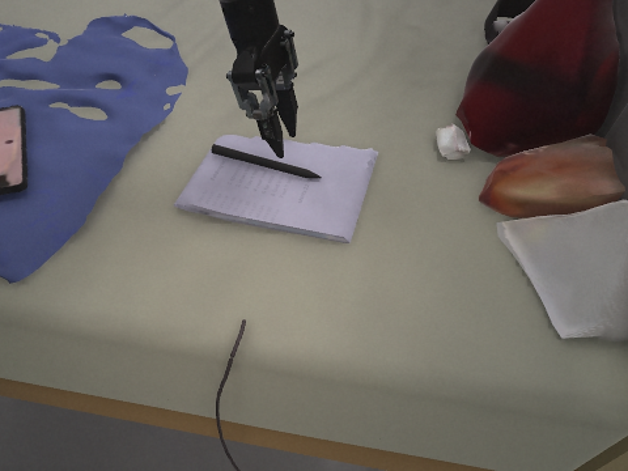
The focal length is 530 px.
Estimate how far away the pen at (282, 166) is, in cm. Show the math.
Physical size ≈ 14.0 cm
Endpoints: (212, 148), (321, 177)
Apparent size = √((321 - 212)² + (177 - 148)²) = 113 px
Distance = focal length · physical size / apparent size = 530 · 14.0 / 113 = 65.7 cm
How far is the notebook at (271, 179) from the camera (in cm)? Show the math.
Physical size ≈ 20.1 cm
Endpoints: (198, 166), (364, 197)
Apparent size = √((364 - 198)² + (197 - 166)²) = 169 px
Distance = focal length · physical size / apparent size = 530 · 20.1 / 169 = 63.0 cm
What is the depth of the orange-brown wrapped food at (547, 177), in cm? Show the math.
Physical size ≈ 8.1 cm
Endpoints: (540, 147), (557, 214)
Apparent size = √((557 - 540)² + (214 - 147)²) = 69 px
Distance = focal length · physical size / apparent size = 530 · 8.1 / 69 = 62.2 cm
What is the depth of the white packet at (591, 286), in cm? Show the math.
Physical size ≈ 12.9 cm
Endpoints: (578, 212), (601, 338)
Apparent size = √((601 - 578)² + (338 - 212)²) = 128 px
Distance = focal length · physical size / apparent size = 530 · 12.9 / 128 = 53.4 cm
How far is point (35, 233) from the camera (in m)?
0.587
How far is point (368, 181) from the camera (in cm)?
63.4
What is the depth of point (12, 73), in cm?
78.3
